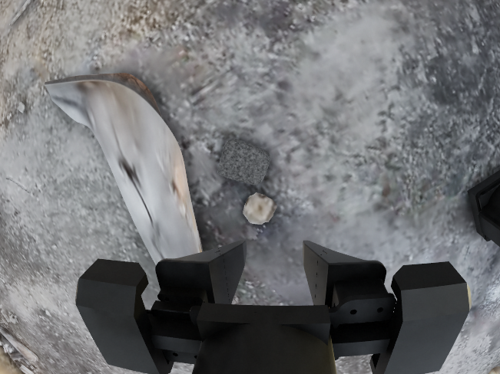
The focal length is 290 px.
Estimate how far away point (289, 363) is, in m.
0.08
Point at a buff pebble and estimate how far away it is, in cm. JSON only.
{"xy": [255, 206], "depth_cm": 26.1}
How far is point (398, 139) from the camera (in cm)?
24.8
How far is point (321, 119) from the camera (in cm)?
24.2
